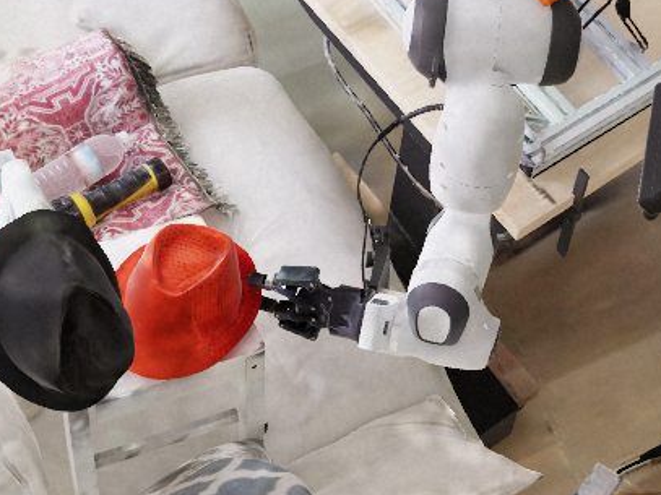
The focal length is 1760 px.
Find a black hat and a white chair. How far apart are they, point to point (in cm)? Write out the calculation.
Black hat: at (75, 354), depth ≈ 221.7 cm
White chair: at (250, 404), depth ≈ 252.8 cm
Difference in the image plane ≈ 21.2 cm
Depth difference = 252.8 − 221.7 = 31.1 cm
Distance = √(difference in the image plane² + depth difference²) = √(21.2² + 31.1²) = 37.6 cm
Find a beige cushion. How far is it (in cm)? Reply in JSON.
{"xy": [405, 450], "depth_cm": 249.6}
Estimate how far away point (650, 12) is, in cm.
269.7
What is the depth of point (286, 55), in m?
3.611
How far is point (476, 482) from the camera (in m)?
2.397
